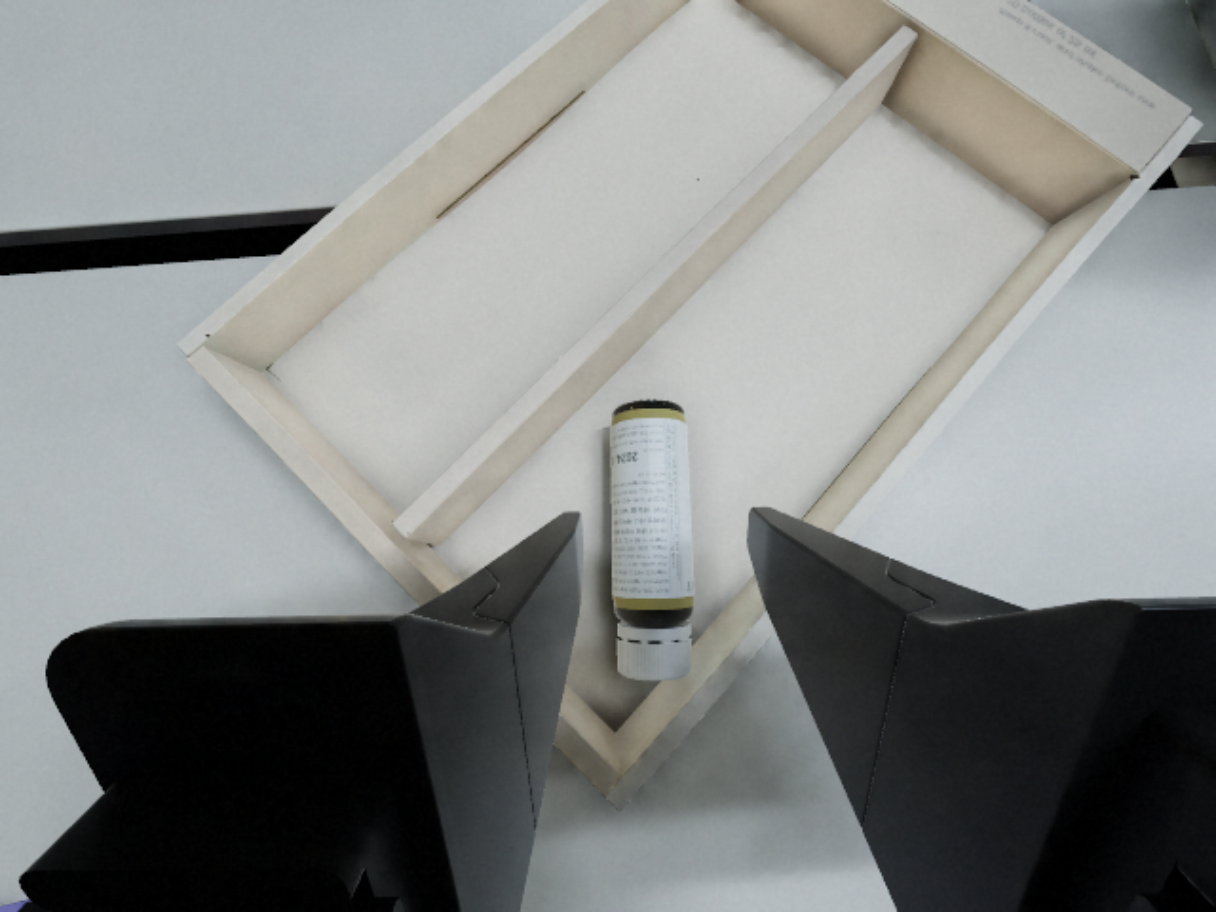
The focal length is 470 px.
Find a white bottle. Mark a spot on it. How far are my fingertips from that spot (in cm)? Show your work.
Where the fingertips would meet: pixel (665, 532), depth ≈ 11.0 cm
White bottle: pixel (656, 443), depth ≈ 13.6 cm
Ahead = object depth - fingertip depth = 13.6 - 11.0 = 2.6 cm
Right of the fingertips ≈ 0.1 cm
Down from the fingertips ≈ -2.1 cm
Straight-line distance = √(ahead² + right² + down²) = √(2.6² + 0.1² + (-2.1)²) = 3.3 cm
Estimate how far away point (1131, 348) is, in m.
0.173
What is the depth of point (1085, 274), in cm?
17.9
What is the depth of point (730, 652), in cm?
12.3
